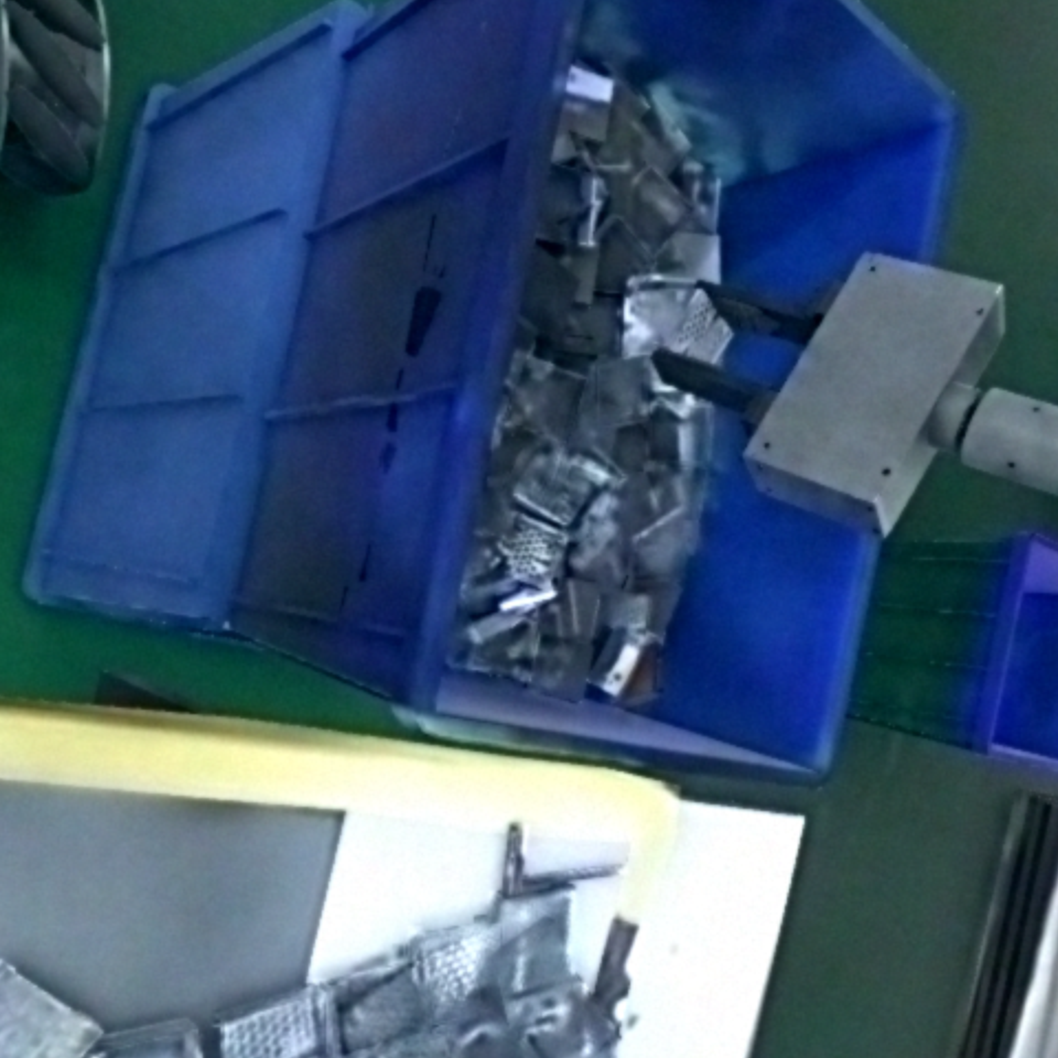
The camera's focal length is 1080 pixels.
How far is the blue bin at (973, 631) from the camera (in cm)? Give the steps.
Real span ≈ 34.9 cm
Opposite edges: (978, 755), (1024, 533)
Apparent span = √((1024 - 978)² + (755 - 533)²) = 227 px
Depth = focal length · real span / apparent span = 1080 · 34.9 / 227 = 166.0 cm
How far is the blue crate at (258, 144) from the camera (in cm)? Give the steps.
Real span ≈ 48.1 cm
Opposite edges: (143, 625), (237, 55)
Apparent span = √((237 - 143)² + (625 - 55)²) = 578 px
Depth = focal length · real span / apparent span = 1080 · 48.1 / 578 = 89.9 cm
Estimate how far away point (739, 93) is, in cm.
79.3
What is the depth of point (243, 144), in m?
0.878
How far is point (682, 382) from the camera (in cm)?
66.7
